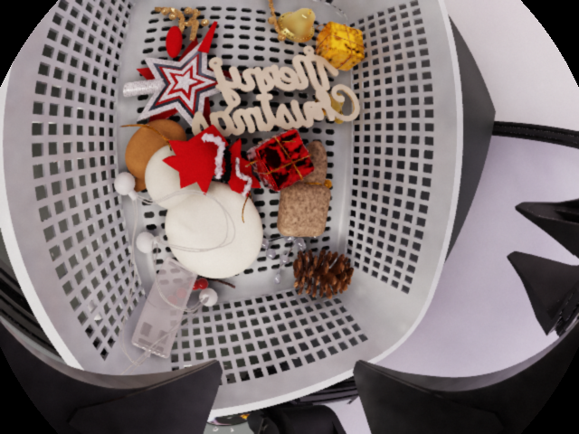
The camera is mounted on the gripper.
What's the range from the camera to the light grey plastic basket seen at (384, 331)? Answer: Roughly 0.164 m
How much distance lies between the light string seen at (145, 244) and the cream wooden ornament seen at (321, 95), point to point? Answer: Roughly 0.180 m
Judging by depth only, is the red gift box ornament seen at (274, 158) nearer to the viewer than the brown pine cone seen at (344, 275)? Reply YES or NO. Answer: YES
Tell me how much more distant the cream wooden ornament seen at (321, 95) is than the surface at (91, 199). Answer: Roughly 0.058 m
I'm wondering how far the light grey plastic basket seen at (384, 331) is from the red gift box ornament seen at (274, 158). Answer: Roughly 0.171 m
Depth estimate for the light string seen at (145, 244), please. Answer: Roughly 0.140 m
